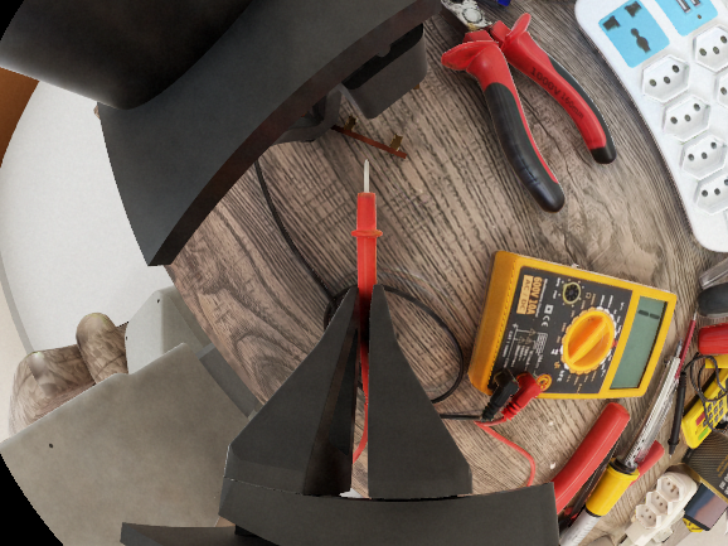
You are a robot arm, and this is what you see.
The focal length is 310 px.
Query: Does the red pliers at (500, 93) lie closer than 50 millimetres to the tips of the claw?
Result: No.
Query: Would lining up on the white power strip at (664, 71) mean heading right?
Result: Yes.
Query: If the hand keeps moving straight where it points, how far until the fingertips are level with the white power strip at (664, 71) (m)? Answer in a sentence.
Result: In the pointing direction, the distance still to close between the jaws and the white power strip at (664, 71) is 0.075 metres.
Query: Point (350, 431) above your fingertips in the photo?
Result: No.
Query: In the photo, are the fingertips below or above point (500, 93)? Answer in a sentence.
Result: In the photo, the fingertips are below point (500, 93).
